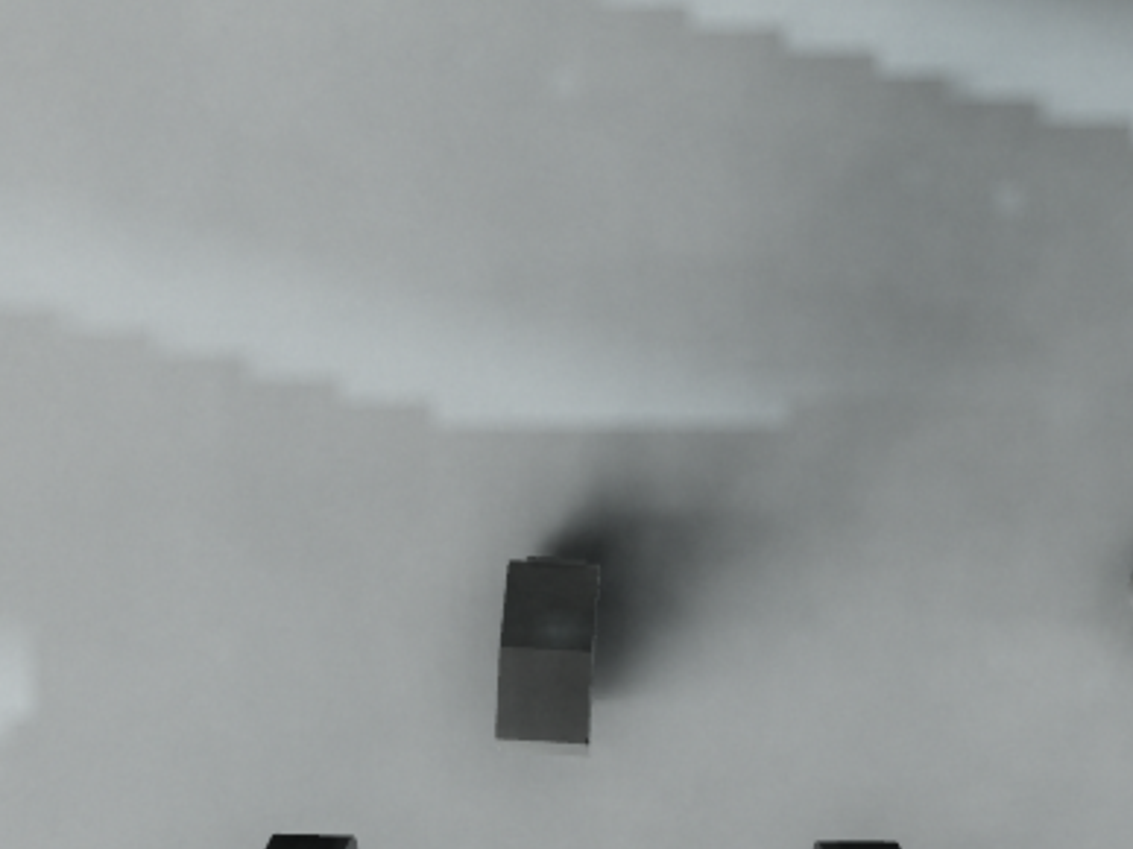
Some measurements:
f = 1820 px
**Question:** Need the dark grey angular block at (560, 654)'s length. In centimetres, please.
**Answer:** 2.2

